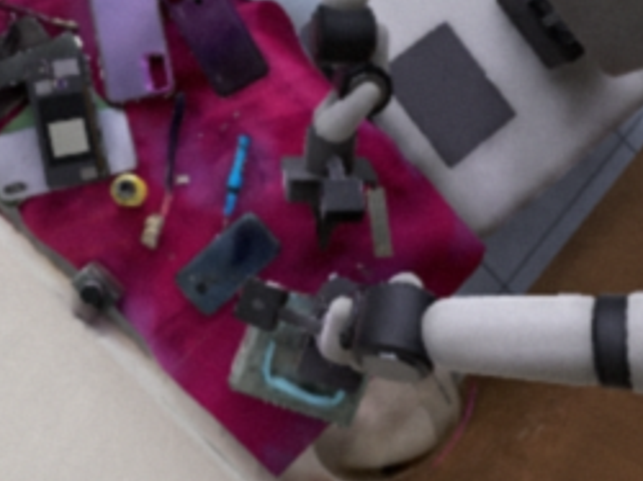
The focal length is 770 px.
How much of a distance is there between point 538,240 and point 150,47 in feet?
2.890

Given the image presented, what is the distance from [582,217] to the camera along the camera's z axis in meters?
1.498

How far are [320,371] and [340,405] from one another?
0.115m

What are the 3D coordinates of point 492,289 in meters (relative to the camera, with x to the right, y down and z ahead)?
(0.324, 0.089, 1.475)

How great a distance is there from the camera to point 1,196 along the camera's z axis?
0.887 m

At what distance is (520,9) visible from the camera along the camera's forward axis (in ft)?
3.927

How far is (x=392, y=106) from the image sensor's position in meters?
1.235

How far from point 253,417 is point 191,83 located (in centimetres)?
41.2

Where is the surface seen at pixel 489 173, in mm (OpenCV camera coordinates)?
(279, -112, 1263)

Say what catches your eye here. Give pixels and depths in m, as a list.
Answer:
- white phone (14, 150): 0.885 m
- purple back cover (222, 34): 0.927 m
- lavender phone (122, 70): 0.907 m
- dark blue phone (232, 266): 0.940 m

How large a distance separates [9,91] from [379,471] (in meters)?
0.761

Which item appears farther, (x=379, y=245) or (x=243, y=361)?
(x=379, y=245)

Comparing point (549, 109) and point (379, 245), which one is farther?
point (549, 109)

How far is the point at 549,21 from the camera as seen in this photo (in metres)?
1.155

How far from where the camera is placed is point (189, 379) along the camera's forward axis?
37.31 inches

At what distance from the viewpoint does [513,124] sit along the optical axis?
1265 millimetres

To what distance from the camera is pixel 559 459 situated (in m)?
1.003
